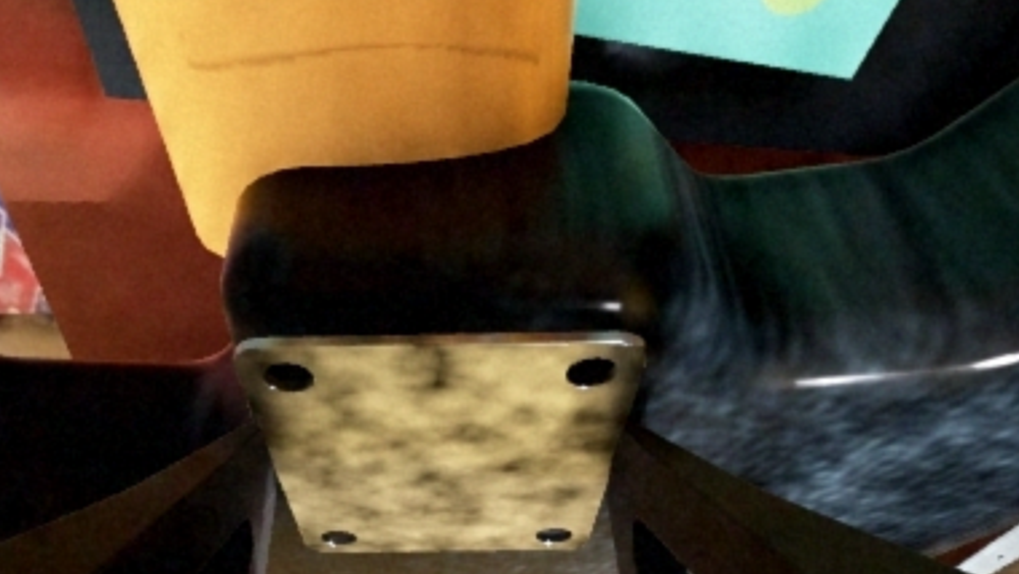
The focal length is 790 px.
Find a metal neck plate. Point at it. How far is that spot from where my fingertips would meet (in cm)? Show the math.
Where the fingertips would meet: at (441, 459), depth ≈ 11.8 cm
Metal neck plate: at (486, 430), depth ≈ 11.0 cm
Ahead = object depth - fingertip depth = 11.0 - 11.8 = -0.8 cm
Right of the fingertips ≈ 0.6 cm
Down from the fingertips ≈ -0.5 cm
Distance = √(ahead² + right² + down²) = √((-0.8)² + 0.6² + (-0.5)²) = 1.1 cm
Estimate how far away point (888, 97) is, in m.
0.145
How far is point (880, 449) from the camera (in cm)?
12.0
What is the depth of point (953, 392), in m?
0.107
